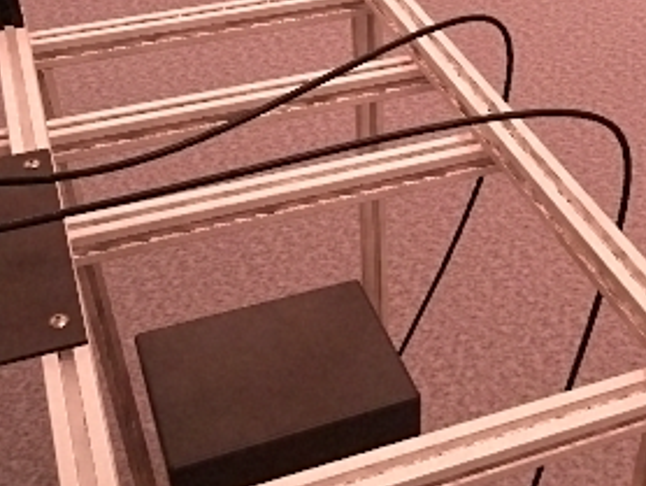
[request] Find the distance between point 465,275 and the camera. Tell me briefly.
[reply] About 1.454 meters.
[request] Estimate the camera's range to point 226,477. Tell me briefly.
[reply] Around 0.789 meters.
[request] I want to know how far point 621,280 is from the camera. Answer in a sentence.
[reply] It's roughly 0.460 meters from the lens.
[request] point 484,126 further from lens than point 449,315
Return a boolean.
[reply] false
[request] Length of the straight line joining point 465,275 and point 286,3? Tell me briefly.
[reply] Estimated: 0.773 meters.
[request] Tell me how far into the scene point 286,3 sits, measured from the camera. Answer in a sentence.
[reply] I'd estimate 0.753 meters.
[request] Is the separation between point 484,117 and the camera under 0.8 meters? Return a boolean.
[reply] true
